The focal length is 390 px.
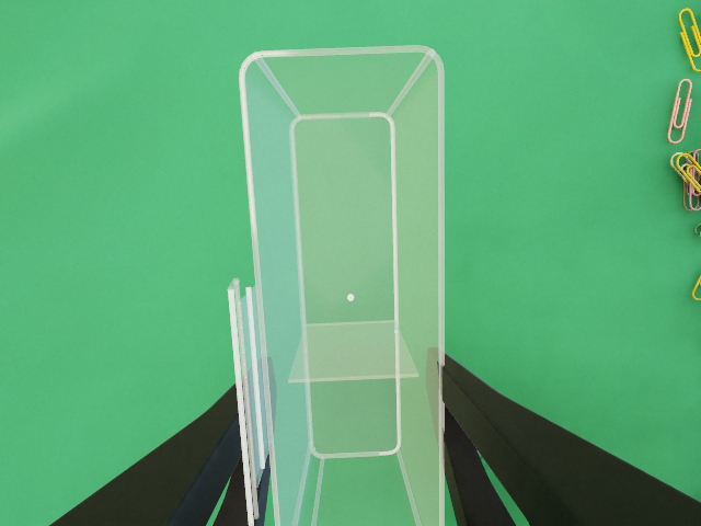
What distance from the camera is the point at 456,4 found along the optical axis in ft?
0.546

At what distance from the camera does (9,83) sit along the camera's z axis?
166 millimetres

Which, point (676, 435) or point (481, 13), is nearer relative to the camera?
point (481, 13)

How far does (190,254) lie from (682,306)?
9.45 inches

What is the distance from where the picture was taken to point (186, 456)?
65 millimetres

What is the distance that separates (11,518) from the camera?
201 mm

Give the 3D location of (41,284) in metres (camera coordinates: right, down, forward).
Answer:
(-0.143, 0.010, 0.181)

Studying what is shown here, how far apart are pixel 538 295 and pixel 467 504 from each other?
0.125 meters

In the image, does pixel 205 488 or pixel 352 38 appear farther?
pixel 352 38

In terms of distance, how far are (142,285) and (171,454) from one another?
0.137 metres

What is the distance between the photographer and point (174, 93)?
0.554 ft

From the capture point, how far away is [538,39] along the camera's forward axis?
0.558 ft

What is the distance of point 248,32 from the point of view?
0.166 metres

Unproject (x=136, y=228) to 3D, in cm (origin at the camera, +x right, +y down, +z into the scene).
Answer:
(-9.7, -1.6, 17.8)

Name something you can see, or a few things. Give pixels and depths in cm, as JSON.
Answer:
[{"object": "small pink paper clip", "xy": [675, 113], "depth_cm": 17.6}, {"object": "clear plastic organizer", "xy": [308, 130], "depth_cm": 15.2}, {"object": "small yellow paper clip", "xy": [694, 26], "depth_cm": 17.0}]

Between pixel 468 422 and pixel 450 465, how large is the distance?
0.022 metres

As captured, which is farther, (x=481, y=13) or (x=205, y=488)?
(x=481, y=13)

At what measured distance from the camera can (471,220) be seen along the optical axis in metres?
0.183
